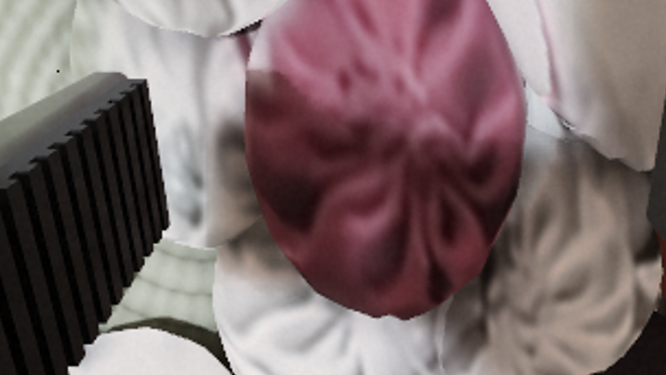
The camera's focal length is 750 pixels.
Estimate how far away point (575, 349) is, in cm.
15.4
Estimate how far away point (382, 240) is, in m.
0.141
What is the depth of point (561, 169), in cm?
14.9
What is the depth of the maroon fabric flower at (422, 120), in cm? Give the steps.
True size ≈ 5.3 cm
Endpoints: (245, 114), (525, 125)
Apparent size = √((525 - 245)² + (125 - 114)²) = 280 px
Depth = focal length · true size / apparent size = 750 · 5.3 / 280 = 14.2 cm
